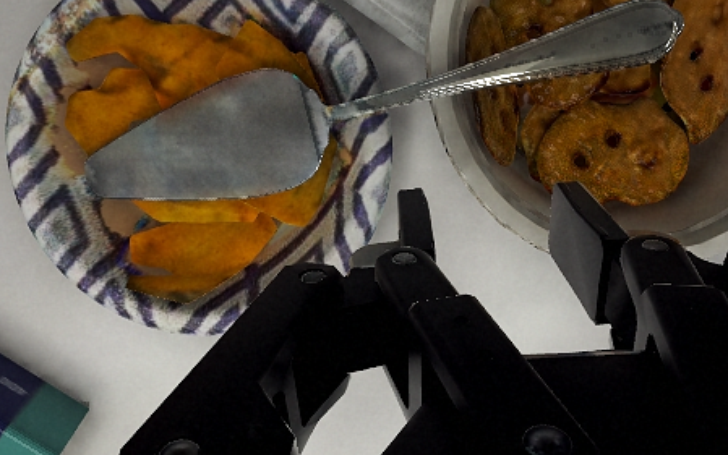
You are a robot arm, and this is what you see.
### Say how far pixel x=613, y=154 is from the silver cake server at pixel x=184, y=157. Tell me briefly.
Estimated: 0.173 metres.

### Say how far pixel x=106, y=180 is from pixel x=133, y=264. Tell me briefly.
Estimated: 0.037 metres.

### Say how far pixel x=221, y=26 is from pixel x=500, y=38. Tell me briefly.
Estimated: 0.114 metres.

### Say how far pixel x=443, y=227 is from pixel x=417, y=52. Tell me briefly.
Estimated: 0.078 metres.

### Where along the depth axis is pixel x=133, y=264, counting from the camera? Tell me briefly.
Roughly 0.267 metres.

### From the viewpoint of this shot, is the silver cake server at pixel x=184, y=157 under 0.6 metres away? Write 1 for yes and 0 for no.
1

